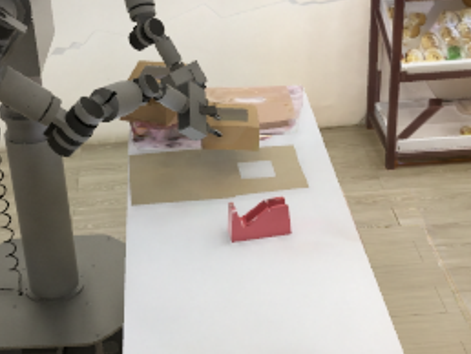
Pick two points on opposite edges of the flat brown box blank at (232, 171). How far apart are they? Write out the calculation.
Actual size ≈ 49.6 cm
Endpoints: (129, 179), (300, 166)
Apparent size = √((300 − 129)² + (179 − 166)²) = 171 px
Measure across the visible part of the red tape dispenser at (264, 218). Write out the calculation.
Actual size ≈ 15.9 cm
Endpoints: (228, 223), (289, 215)
Apparent size = √((289 − 228)² + (223 − 215)²) = 62 px
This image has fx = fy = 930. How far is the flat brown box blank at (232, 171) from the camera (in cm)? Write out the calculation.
Distance from the camera = focal length × actual size ÷ apparent size = 930 × 49.6 ÷ 171 = 269.8 cm
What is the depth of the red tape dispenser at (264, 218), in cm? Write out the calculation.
Distance from the camera = focal length × actual size ÷ apparent size = 930 × 15.9 ÷ 62 = 238.5 cm
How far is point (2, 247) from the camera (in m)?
3.16
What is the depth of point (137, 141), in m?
2.89
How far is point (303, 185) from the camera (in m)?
2.59
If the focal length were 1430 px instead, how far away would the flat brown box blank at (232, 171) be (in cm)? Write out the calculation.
Distance from the camera = focal length × actual size ÷ apparent size = 1430 × 49.6 ÷ 171 = 414.8 cm
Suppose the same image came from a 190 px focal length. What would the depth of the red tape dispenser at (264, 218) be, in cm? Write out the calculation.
Distance from the camera = focal length × actual size ÷ apparent size = 190 × 15.9 ÷ 62 = 48.7 cm
